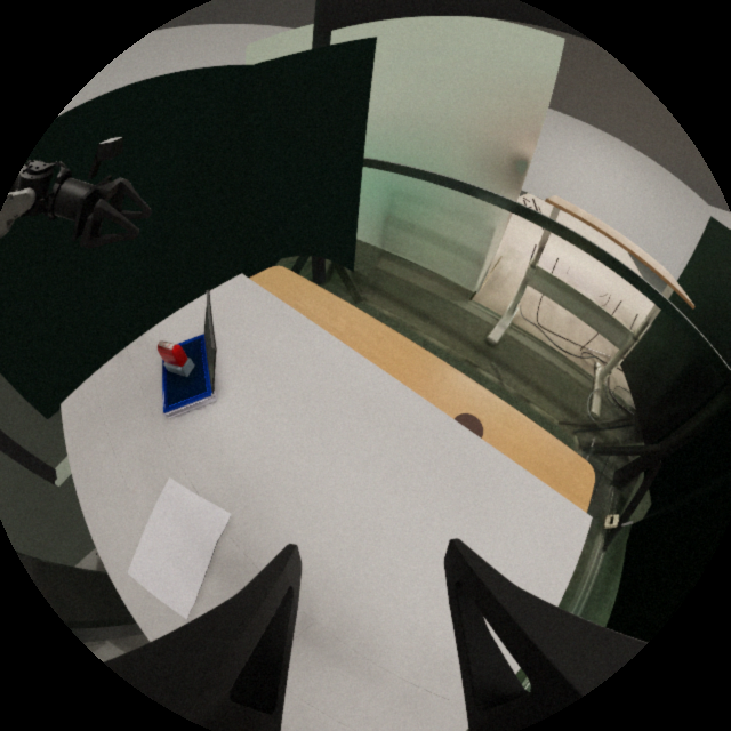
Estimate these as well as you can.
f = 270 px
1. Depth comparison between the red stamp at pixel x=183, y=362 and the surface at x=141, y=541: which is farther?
The red stamp at pixel x=183, y=362, I'd say.
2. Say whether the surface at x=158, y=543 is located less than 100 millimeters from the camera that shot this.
No.
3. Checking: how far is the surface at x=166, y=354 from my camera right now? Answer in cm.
Close to 31.6 centimeters.
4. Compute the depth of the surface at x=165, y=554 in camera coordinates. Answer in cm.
Around 20.2 centimeters.
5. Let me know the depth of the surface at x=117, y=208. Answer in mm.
I'd estimate 245 millimeters.
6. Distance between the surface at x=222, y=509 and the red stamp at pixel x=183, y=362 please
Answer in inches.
Looks like 8.4 inches.
